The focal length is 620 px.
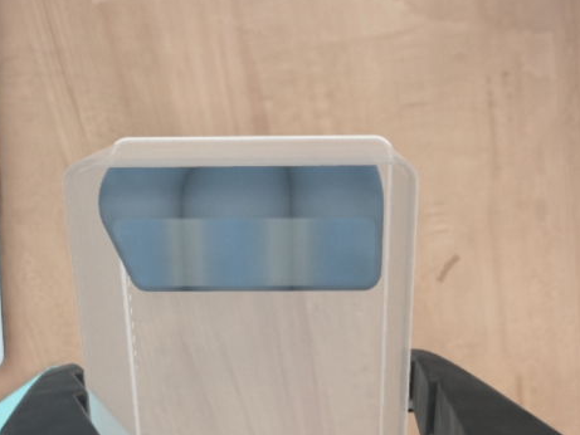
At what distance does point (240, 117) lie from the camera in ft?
0.543

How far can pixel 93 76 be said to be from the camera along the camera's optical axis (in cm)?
16.3

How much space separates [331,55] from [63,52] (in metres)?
0.070

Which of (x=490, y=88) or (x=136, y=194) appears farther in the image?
(x=490, y=88)

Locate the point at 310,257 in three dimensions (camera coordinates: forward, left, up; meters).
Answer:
(0.103, -0.003, -0.007)

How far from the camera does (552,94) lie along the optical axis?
0.535 feet

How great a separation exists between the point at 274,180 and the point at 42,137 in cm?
9.2

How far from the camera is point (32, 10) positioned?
0.159m

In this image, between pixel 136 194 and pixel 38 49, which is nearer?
pixel 136 194

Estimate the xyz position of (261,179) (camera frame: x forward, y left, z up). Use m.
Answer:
(0.104, 0.005, 0.006)

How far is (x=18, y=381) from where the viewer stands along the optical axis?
187mm

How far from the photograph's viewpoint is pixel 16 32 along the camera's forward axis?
0.161 metres

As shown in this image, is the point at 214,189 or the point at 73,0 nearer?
the point at 214,189

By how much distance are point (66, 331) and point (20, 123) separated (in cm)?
6.1

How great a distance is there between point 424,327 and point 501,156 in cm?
5.4

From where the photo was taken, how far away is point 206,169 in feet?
0.349

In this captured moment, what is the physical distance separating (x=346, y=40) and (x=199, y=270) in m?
0.084

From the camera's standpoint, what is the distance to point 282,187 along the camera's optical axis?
4.02 inches

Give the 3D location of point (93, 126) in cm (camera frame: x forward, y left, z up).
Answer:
(16.7, 5.3, 2.5)

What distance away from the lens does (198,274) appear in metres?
0.104

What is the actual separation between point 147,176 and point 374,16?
8.3cm
